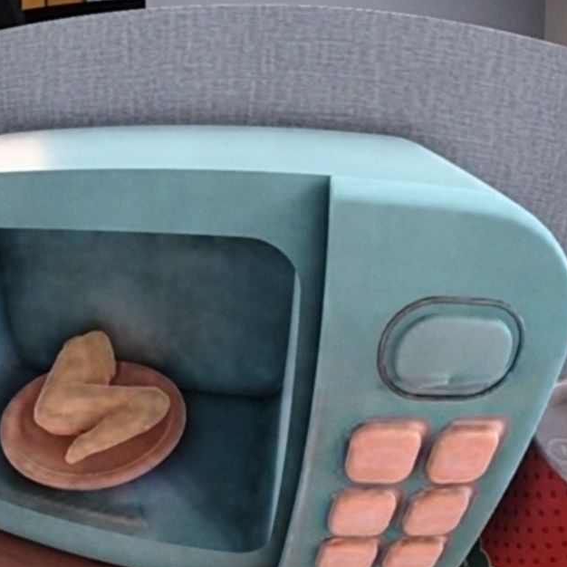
1. Guess how far the chicken wing located at 119,414 is from the lens. In centimeters, please. Number only.
16.6
2. Guess how far the surface at 488,332 is from the lens. In centimeters, please. Number only.
9.2
3. Guess how far the surface at 442,217 is from the lens. In centimeters, please. Number only.
8.5
4. Guess how far the surface at 429,418 is from the lens. In centimeters, please. Number only.
10.4
5. Guess how far the surface at 206,491 is from the lens. In centimeters, please. Number only.
16.8
6. Guess how far the surface at 171,66 is from the lens. In centimeters, please. Number only.
16.7
7. distance from camera to the surface at 119,338, in centimeters? Number only.
21.6
